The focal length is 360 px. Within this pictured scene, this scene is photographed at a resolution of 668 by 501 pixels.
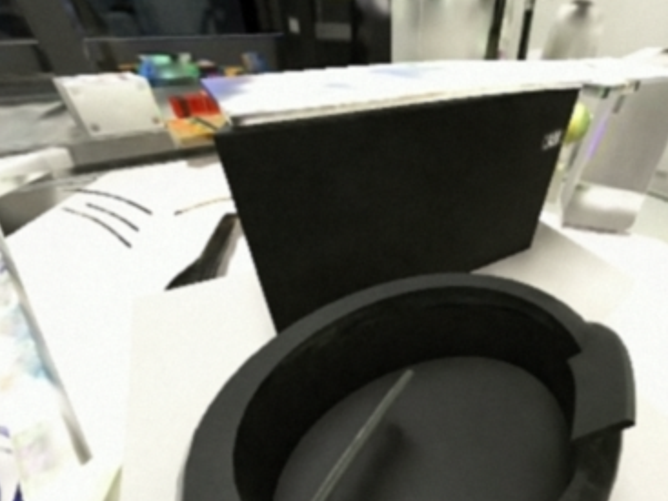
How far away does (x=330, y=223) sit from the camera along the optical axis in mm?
232

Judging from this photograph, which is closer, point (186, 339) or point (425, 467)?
point (425, 467)

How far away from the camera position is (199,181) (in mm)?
851

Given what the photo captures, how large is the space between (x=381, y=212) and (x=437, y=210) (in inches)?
1.93

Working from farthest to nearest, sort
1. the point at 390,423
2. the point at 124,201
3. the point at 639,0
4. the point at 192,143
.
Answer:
the point at 639,0 → the point at 192,143 → the point at 124,201 → the point at 390,423

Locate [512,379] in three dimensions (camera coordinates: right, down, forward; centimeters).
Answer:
(12.4, 8.9, 21.4)

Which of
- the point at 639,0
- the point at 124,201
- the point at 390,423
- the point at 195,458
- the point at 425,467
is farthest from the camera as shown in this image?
the point at 639,0

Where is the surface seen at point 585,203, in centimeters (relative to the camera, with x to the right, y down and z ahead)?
(42.6, -7.9, 53.7)

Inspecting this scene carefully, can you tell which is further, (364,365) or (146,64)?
(146,64)

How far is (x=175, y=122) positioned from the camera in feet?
3.091

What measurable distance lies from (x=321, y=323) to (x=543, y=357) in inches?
5.67

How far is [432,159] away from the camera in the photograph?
0.776 feet

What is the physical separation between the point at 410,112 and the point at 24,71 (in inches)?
52.87

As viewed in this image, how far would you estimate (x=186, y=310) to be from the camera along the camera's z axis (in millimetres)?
320

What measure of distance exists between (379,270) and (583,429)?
0.176 m

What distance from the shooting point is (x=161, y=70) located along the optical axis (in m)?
1.352

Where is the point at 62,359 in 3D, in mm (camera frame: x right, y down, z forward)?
(-271, 125, 448)

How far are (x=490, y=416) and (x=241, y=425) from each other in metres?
0.143

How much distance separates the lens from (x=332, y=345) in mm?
201

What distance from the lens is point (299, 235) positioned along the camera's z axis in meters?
0.229

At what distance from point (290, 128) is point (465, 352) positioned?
0.176m

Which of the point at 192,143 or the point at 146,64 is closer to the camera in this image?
the point at 192,143

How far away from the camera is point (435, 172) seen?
24.3 cm
